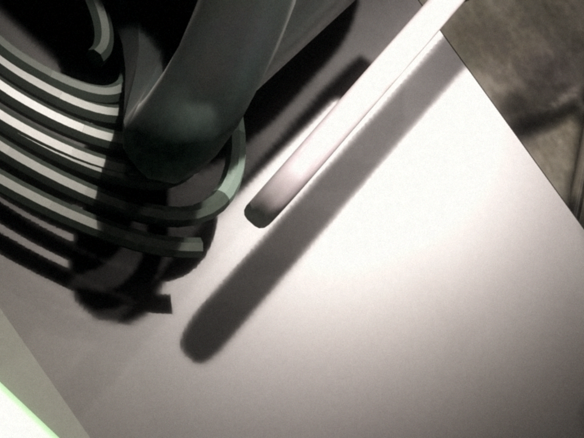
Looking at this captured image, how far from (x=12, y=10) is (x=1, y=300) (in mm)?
73

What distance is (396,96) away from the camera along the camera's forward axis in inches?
18.43

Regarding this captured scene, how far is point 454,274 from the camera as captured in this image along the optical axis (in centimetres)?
45.1

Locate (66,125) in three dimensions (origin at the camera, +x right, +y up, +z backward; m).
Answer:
(-0.047, 0.020, -0.395)

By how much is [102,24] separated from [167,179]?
0.05 metres

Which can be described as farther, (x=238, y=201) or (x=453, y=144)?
(x=453, y=144)

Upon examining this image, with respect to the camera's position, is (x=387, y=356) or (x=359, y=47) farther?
(x=359, y=47)

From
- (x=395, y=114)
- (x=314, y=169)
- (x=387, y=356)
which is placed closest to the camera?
(x=314, y=169)

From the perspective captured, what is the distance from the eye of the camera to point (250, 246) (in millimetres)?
428

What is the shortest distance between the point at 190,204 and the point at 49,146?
45mm

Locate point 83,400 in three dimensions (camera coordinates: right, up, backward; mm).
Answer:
(-43, -38, -392)

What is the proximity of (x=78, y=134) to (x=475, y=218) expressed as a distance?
4.43 inches

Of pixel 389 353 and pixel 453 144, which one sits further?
pixel 453 144

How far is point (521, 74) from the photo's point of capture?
157.2cm

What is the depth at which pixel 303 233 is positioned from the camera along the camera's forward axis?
0.44 metres

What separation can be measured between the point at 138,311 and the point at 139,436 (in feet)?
0.09

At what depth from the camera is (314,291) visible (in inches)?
16.94

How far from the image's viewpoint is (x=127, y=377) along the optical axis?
1.308 feet

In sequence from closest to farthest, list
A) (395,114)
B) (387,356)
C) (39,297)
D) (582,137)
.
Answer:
(39,297) < (387,356) < (395,114) < (582,137)

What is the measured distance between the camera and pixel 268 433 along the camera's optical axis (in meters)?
0.41

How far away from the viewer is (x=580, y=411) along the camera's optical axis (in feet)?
1.47

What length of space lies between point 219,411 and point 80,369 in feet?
0.10

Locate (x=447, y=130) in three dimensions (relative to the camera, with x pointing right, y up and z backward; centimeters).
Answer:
(3.9, 2.2, -47.1)
